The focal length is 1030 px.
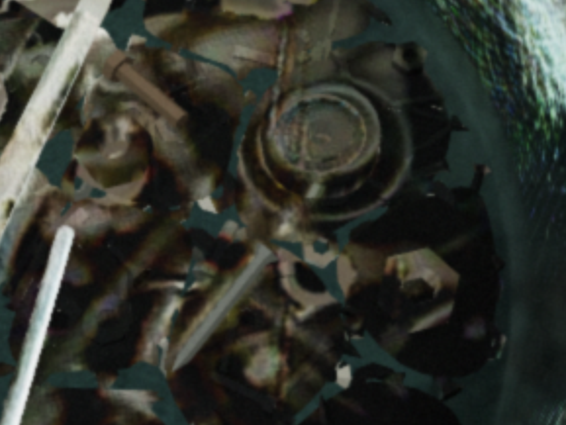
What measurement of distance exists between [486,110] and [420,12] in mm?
38

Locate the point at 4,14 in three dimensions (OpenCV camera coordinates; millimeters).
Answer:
(-87, -62, 316)

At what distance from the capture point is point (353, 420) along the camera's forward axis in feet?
0.86

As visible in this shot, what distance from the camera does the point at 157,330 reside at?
27.2 centimetres

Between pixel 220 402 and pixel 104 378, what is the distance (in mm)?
32

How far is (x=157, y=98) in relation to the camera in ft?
0.95

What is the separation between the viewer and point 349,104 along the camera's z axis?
0.962 ft

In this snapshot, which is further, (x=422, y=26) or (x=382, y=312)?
(x=422, y=26)

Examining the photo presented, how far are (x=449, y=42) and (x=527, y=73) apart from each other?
0.04 meters

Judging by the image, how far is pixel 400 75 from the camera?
0.31m

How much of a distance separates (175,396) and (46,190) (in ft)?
0.23

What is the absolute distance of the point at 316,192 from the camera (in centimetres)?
28.6

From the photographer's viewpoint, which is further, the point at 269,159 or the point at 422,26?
the point at 422,26

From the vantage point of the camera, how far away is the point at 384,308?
0.27 m

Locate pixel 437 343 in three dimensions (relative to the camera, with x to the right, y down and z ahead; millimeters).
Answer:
(40, 34, 272)

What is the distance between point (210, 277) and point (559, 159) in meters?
0.10

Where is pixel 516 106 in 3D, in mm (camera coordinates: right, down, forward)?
(61, -28, 271)

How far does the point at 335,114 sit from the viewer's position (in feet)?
0.95

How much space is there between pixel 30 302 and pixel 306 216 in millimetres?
79

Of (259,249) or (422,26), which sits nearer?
(259,249)

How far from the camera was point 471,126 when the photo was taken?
0.30 m
